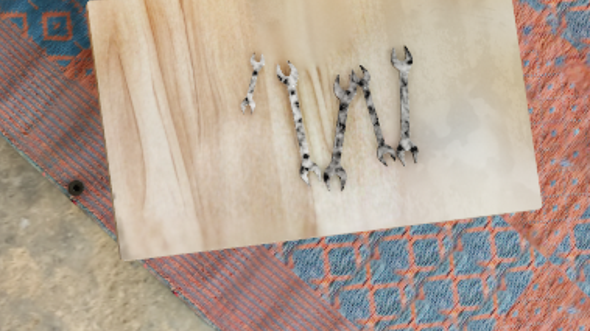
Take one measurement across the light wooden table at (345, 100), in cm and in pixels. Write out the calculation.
Physical size ≈ 64.1 cm
Opposite edges: (102, 131), (522, 79)
Size in pixels = √((522 - 102)² + (131 - 79)²) = 423 px
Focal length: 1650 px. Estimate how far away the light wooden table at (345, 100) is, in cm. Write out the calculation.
Depth = focal length × physical size / size in pixels = 1650 × 64.1 / 423 = 250.0 cm
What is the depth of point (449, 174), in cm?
245.6
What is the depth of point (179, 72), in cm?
236.5
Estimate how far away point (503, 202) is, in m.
2.48
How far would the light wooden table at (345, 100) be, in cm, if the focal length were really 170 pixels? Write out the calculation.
Depth = focal length × physical size / size in pixels = 170 × 64.1 / 423 = 25.8 cm
